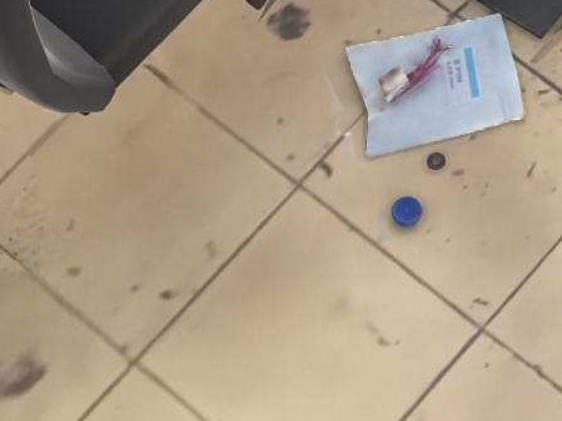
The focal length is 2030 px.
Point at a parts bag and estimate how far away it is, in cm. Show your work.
Position in the image: (413, 94)
Endpoints: (363, 101), (515, 67)
Apparent size = √((515 − 363)² + (101 − 67)²) = 156 px
Actual size ≈ 19.4 cm
Distance from the camera = focal length × actual size / apparent size = 2030 × 19.4 / 156 = 252.4 cm
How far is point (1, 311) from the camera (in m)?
2.479
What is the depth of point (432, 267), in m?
2.431
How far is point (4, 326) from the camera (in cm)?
247.1
